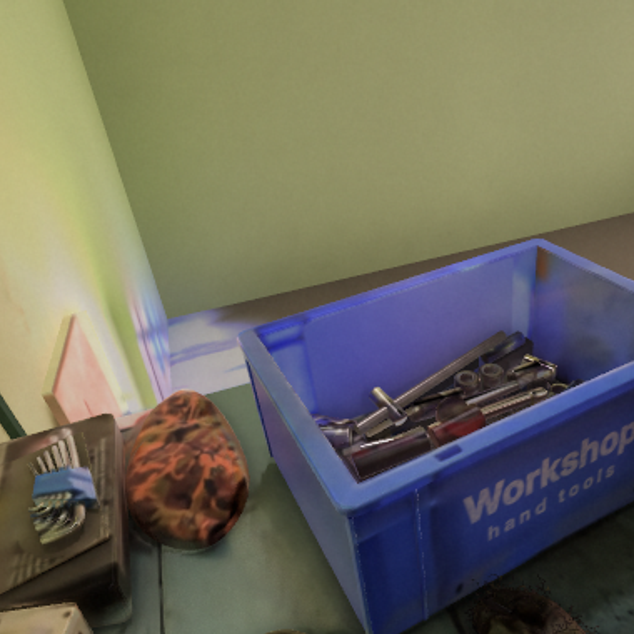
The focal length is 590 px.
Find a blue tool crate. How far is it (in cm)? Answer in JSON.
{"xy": [546, 462], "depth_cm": 46.6}
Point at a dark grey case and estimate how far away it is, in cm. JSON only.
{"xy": [109, 576], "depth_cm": 49.1}
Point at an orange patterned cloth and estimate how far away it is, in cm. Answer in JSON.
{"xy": [196, 467], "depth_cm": 61.2}
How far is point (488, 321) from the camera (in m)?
0.70
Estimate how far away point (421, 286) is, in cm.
63.4
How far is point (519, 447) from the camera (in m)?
0.44
